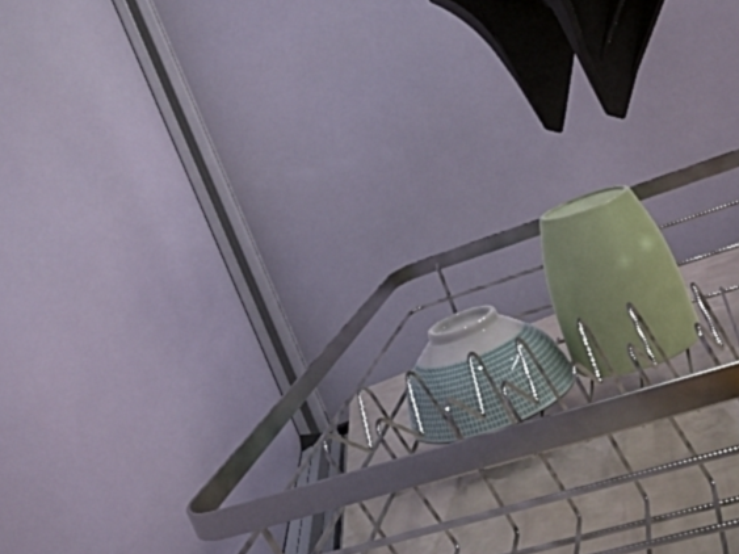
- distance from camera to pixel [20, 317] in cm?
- 45.1cm.
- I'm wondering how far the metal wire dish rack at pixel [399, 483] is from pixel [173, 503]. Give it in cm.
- 23.5cm.
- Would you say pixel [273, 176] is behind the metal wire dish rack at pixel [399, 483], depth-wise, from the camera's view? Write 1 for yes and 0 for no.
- 1
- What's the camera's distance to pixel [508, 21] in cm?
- 64.1cm.
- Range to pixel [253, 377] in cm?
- 88.9cm.
